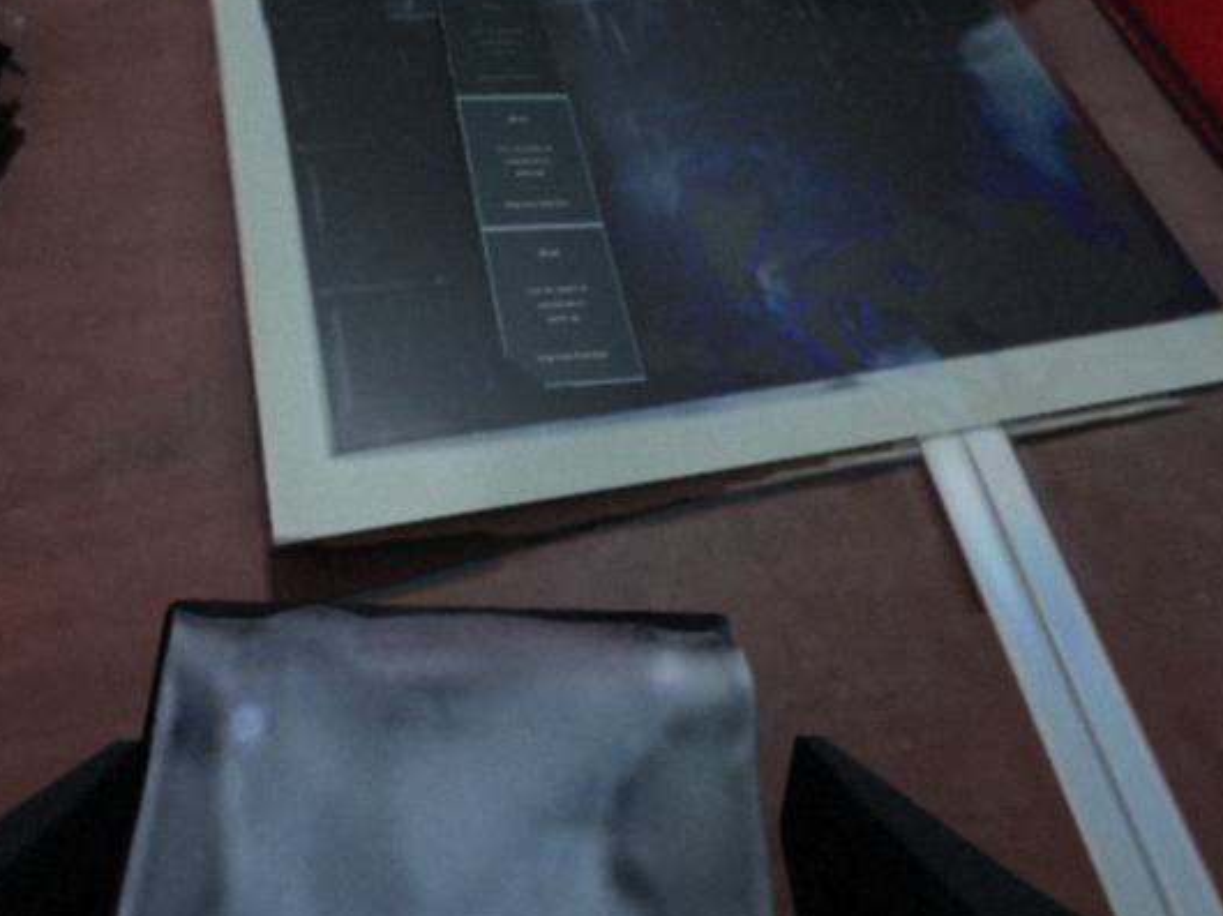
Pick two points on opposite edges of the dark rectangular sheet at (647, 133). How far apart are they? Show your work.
True span ≈ 21.7 cm
Endpoints: (231, 183), (1068, 83)
Span in pixels = √((1068 - 231)² + (183 - 83)²) = 843 px
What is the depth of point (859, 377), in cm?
20.5
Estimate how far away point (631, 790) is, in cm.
6.8
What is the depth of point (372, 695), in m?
0.069
